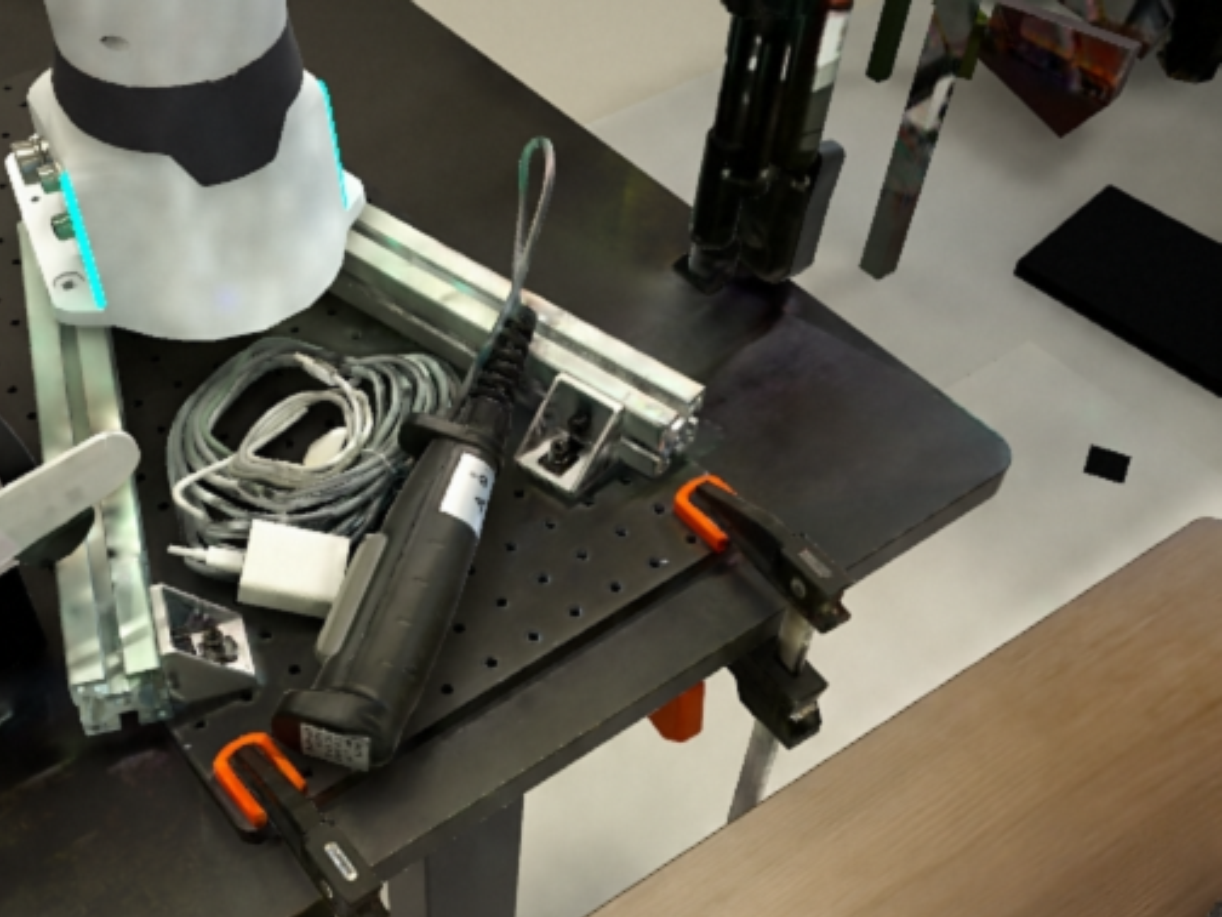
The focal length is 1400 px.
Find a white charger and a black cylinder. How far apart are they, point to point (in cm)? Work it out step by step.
White charger: at (277, 576), depth: about 65.1 cm
Black cylinder: at (381, 641), depth: about 60.6 cm
Gap in the image plane: about 5.8 cm
Depth gap = 65.1 - 60.6 = 4.5 cm
Straight-line distance = sqrt(gap in the image plane^2 + depth gap^2) = sqrt(5.8^2 + 4.5^2) = 7.3 cm
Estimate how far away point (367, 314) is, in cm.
80.8
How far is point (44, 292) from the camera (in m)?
0.760
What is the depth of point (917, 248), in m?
2.049
